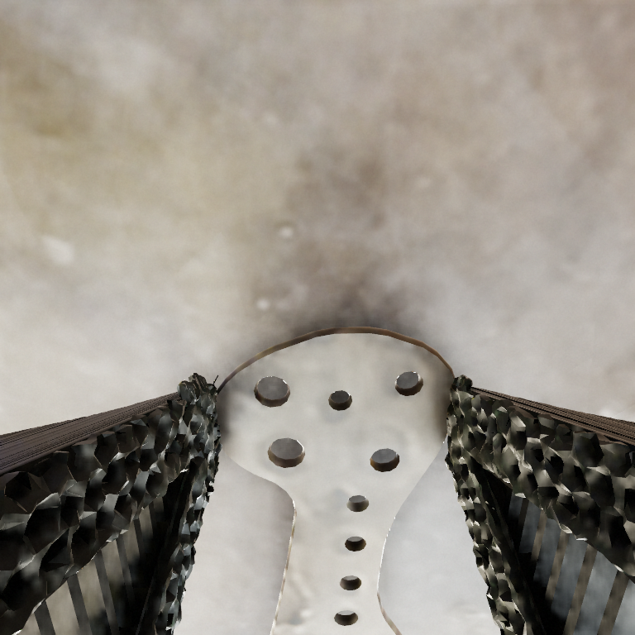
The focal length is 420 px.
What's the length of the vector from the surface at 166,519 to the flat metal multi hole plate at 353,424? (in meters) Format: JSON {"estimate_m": 0.042}
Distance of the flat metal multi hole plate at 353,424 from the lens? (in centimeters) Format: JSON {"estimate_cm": 9.5}
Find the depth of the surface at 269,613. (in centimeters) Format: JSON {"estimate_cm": 15.5}
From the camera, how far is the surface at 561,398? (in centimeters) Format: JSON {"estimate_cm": 11.5}
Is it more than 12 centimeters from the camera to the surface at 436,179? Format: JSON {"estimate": false}
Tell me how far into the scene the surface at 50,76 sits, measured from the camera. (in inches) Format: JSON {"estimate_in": 3.3}
